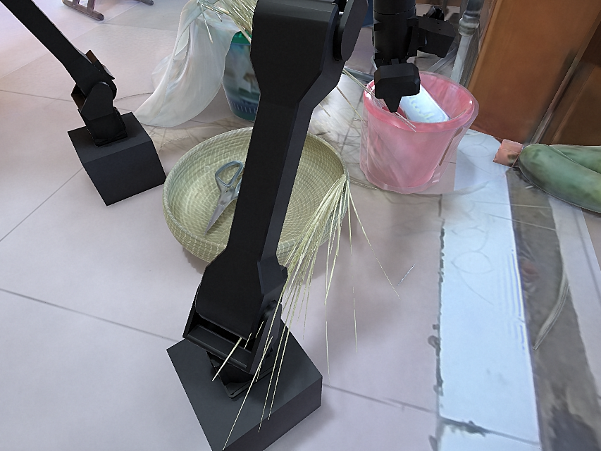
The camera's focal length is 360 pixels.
is the green gourds near [565, 183] further away than 100 cm from cam
[A] No
[B] Yes
=> [A] No
is the spot at pixel [141, 171] further away than 200 cm from cam
[A] Yes
[B] No
=> [B] No
is the grey scissors near [233, 195] further away than 40 cm from cam
[A] No
[B] Yes
=> [B] Yes
is the folding stool near [75, 5] further away than 410 cm from cam
[A] No
[B] Yes
=> [A] No
is the spot at pixel [213, 439] further away than 60 cm from cam
[A] No
[B] Yes
=> [A] No
